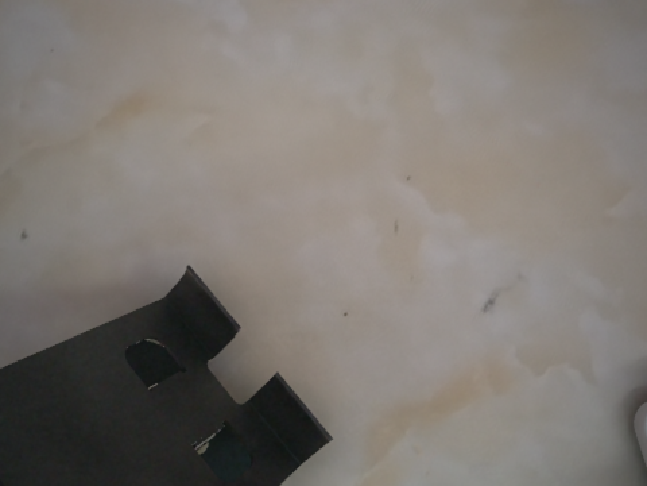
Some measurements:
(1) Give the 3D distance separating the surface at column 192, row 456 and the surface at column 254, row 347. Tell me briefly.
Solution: My estimate is 55 mm.
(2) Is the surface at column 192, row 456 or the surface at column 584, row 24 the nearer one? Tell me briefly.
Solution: The surface at column 192, row 456.
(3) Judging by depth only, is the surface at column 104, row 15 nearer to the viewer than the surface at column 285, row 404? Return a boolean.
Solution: False
